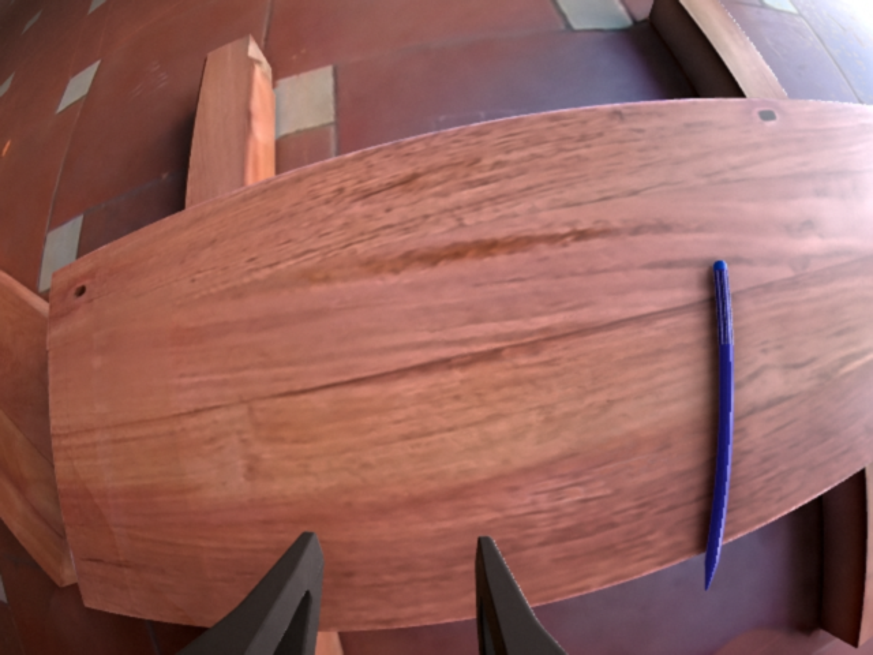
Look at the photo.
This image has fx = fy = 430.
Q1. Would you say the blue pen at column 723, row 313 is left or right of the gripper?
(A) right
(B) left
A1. A

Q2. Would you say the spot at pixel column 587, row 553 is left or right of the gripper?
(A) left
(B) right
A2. B

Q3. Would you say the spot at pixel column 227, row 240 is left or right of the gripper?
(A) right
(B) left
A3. B

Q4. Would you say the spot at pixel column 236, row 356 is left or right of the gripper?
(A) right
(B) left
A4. B

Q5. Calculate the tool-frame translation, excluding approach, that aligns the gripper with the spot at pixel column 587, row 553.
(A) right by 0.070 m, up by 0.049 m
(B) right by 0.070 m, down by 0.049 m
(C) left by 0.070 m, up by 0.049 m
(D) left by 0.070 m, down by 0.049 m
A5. B

